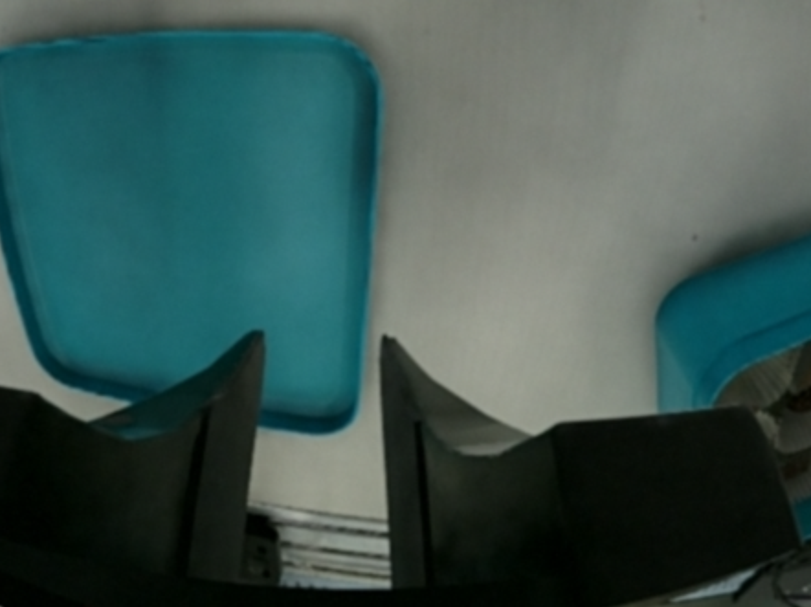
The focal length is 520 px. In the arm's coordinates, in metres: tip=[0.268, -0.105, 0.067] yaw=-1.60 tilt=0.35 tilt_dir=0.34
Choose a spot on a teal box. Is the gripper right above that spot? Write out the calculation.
Teal box: at (742, 332)
Where the gripper would land: (354, 223)
Gap right in the picture ≈ 0.153 m
Gap up in the picture ≈ -0.008 m
Picture right, in the arm's axes = (cos(yaw), sin(yaw)) = (cos(-1.60), sin(-1.60)) = (-0.029, -1.000)
Picture up, in the arm's axes = (-sin(yaw), cos(yaw)) = (1.000, -0.029)
Move = gap right · picture right + gap up · picture up = 0.153 · (-0.029, -1.000) + (-0.008) · (1.000, -0.029) = (-0.012, -0.153) m
Goal = tip + move = (0.268, -0.105) + (-0.012, -0.153) = (0.256, -0.258) m
Length of the move = √((-0.012)² + (-0.153)²) = 0.153 m
Lined up (within 0.02 m)? 0.153 ≥ 0.02, so no
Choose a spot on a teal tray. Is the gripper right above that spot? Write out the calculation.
Teal tray: at (189, 193)
Where the gripper would land: (354, 223)
Gap right in the picture ≈ -0.069 m
Gap up in the picture ≈ 0.008 m
Picture right, in the arm's axes = (cos(yaw), sin(yaw)) = (cos(-1.60), sin(-1.60)) = (-0.029, -1.000)
Picture up, in the arm's axes = (-sin(yaw), cos(yaw)) = (1.000, -0.029)
Move = gap right · picture right + gap up · picture up = -0.069 · (-0.029, -1.000) + 0.008 · (1.000, -0.029) = (0.010, 0.069) m
Goal = tip + move = (0.268, -0.105) + (0.010, 0.069) = (0.278, -0.036) m
Length of the move = √(0.010² + 0.069²) = 0.070 m
Lined up (within 0.02 m)? 0.070 ≥ 0.02, so no
